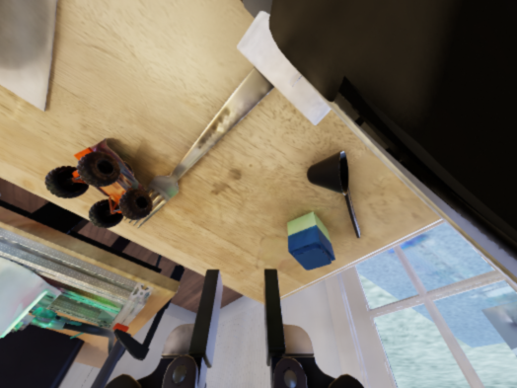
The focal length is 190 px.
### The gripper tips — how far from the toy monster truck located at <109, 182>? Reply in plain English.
Distance from the fingertips to the toy monster truck located at <109, 182>: 5.0 inches.

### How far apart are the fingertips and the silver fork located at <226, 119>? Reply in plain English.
The gap from the gripper tips to the silver fork located at <226, 119> is around 4.5 inches.

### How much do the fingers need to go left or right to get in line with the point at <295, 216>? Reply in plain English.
Measured left/right from the fingertips, the point at <295, 216> sits 2.0 inches right.

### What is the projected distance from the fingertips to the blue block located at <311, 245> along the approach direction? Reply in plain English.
Projected onto the approach axis, the distance from the fingertips to the blue block located at <311, 245> comes to 2.0 inches.

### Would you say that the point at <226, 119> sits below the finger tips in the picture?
No.

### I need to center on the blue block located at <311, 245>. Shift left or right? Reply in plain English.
To reach the blue block located at <311, 245>, the hand has to go right.

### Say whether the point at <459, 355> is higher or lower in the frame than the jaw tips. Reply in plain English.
In the frame, the point at <459, 355> appears lower than the jaw tips.

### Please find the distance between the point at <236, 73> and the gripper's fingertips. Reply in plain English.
The distance separating the point at <236, 73> from the fingertips is 5.4 inches.

